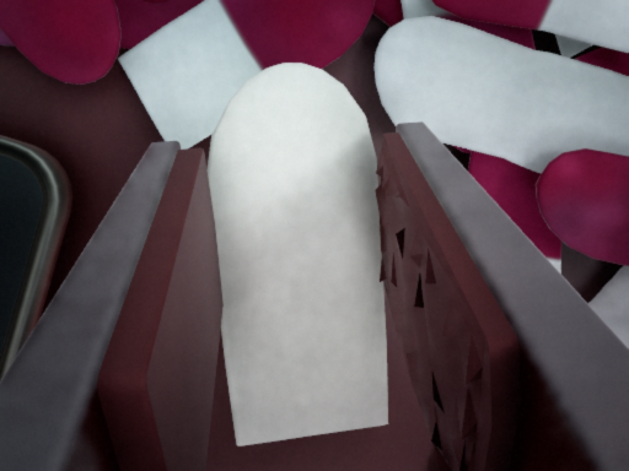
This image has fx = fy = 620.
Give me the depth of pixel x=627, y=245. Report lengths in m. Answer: Approximately 0.121 m.
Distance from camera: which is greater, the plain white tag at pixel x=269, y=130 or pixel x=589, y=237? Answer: Farther: pixel x=589, y=237
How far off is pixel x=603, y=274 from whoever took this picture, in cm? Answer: Looks like 13.8 cm.
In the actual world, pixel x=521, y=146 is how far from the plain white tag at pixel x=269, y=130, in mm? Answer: Around 59 mm, point to point.
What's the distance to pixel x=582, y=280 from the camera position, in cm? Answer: Approximately 13.8 cm.
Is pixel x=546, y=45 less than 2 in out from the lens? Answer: No
